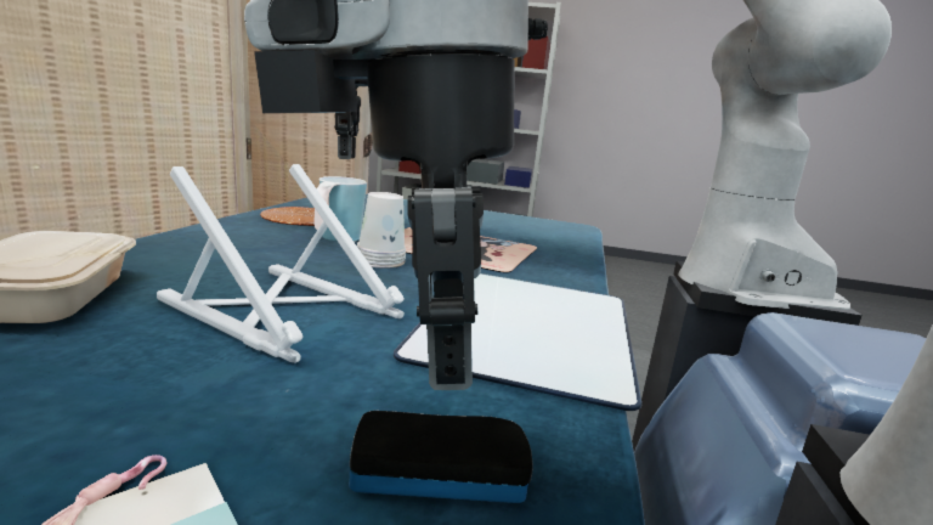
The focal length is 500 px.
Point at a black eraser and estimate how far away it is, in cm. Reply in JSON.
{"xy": [389, 445], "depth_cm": 30.0}
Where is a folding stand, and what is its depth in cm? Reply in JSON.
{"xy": [280, 348], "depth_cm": 43.4}
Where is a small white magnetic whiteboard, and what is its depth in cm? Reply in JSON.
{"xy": [518, 346], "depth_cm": 50.1}
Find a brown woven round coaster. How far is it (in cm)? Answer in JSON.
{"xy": [295, 213], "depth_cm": 98.5}
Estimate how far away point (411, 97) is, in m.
0.226
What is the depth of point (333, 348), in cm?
46.8
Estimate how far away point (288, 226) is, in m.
0.902
